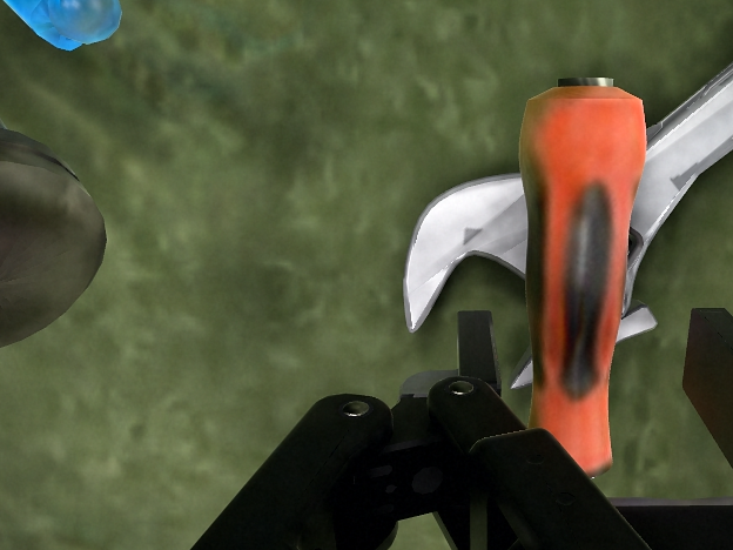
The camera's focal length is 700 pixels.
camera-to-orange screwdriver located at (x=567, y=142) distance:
16.2 cm.
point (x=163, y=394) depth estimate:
23.1 cm.
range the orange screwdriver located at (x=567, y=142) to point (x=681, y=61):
6.7 cm.
